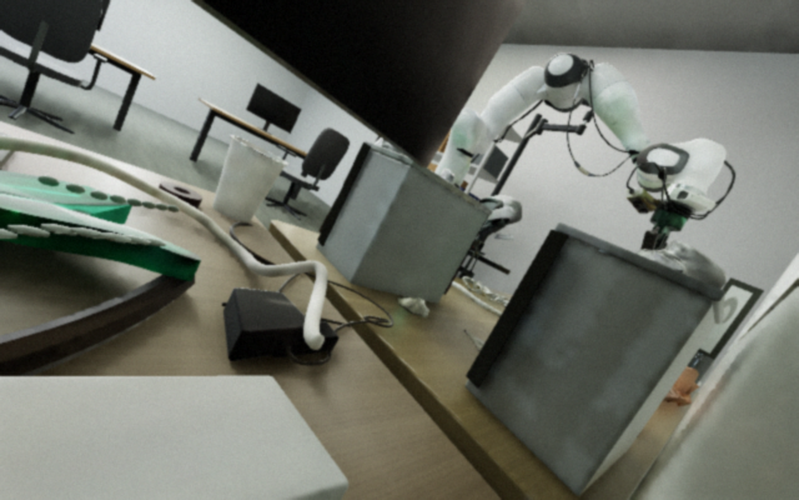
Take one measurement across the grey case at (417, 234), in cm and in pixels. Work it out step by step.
Actual size: about 26.2 cm
Edge pixels: (338, 195), (465, 259)
Apparent size = sqrt((465 - 338)^2 + (259 - 195)^2) = 142 px
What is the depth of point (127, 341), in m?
0.211
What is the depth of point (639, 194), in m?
0.920
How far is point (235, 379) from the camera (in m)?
0.159
